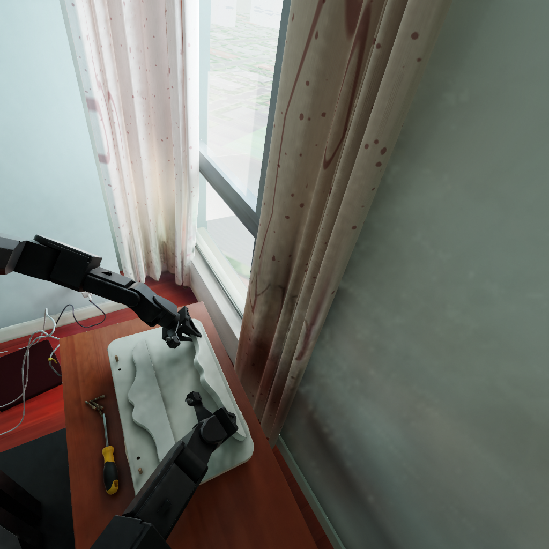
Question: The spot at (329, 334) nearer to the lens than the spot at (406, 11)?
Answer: No

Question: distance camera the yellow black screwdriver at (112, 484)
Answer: About 0.801 meters

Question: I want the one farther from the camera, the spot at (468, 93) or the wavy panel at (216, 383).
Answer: The wavy panel at (216, 383)

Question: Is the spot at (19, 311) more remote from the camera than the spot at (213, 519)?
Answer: Yes

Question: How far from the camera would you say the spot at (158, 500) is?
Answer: About 0.572 meters

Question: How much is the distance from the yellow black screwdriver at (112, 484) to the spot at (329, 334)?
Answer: About 0.669 meters

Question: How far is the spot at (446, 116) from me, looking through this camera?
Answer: About 0.544 meters

